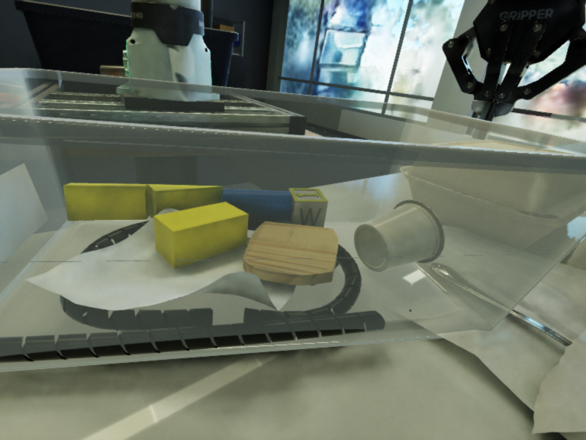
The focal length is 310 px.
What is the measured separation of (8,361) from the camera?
119 mm

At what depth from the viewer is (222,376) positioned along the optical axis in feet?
0.47

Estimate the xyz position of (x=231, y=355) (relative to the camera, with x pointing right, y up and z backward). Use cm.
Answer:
(-3.3, -6.9, -15.5)

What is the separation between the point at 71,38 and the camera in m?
0.70

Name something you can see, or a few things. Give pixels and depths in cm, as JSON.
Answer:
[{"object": "metal spoon", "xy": [523, 318], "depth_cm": 20.5}, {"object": "black strip", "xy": [146, 347], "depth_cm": 13.2}]

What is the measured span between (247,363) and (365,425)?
0.06m

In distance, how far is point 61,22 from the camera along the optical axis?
0.68 m

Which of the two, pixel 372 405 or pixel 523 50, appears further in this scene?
pixel 523 50

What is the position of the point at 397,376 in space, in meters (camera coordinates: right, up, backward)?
(0.052, -0.080, -0.161)

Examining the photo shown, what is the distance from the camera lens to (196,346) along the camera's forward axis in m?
0.14

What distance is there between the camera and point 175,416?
12.4 centimetres

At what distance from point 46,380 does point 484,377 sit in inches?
8.41

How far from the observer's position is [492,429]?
14.5cm

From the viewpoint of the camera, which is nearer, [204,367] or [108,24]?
[204,367]

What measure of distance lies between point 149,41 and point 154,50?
0.55 inches

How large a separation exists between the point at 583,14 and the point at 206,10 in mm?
929

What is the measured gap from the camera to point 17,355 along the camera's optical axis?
11.9cm

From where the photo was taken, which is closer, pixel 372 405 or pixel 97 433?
pixel 97 433
